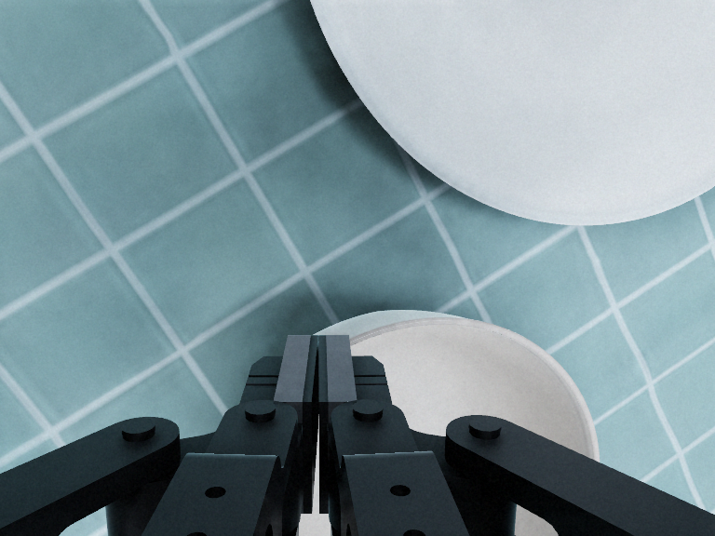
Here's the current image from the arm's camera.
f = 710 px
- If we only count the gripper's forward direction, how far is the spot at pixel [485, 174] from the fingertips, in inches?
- About 3.2 in along the axis.
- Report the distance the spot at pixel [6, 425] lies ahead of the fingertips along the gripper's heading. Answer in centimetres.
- 5.9 cm in the pointing direction.
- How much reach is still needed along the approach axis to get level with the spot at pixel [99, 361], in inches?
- Approximately 2.6 in.
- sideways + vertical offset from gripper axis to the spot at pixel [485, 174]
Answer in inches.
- You'd move 2.0 in right and 1.4 in up.
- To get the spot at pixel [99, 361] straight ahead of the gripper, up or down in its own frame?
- It's down.
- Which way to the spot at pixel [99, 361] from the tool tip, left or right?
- It's left for the spot at pixel [99, 361].
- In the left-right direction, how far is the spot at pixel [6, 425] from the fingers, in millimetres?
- About 97 mm left, I think.
